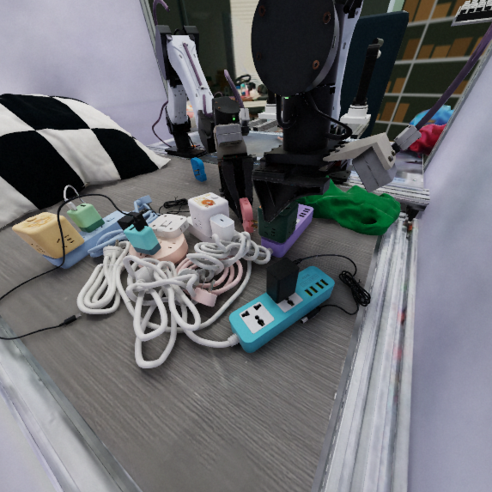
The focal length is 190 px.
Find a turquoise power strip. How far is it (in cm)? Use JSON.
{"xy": [264, 322], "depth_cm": 23.6}
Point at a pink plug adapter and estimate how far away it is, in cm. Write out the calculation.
Location: (249, 215)
Endpoints: (246, 197), (251, 232)
Span in pixels = √((251 − 246)² + (232 − 197)²) = 35 px
True span ≈ 7.2 cm
Distance from the camera = focal length × true span ÷ span in pixels = 190 × 7.2 ÷ 35 = 39.1 cm
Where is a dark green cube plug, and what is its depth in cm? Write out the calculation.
Location: (280, 231)
Endpoints: (257, 221), (296, 221)
Span in pixels = 296 − 257 = 39 px
True span ≈ 7.1 cm
Distance from the camera = focal length × true span ÷ span in pixels = 190 × 7.1 ÷ 39 = 34.6 cm
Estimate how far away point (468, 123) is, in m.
0.443
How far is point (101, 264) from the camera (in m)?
0.324
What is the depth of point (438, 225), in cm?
38.2
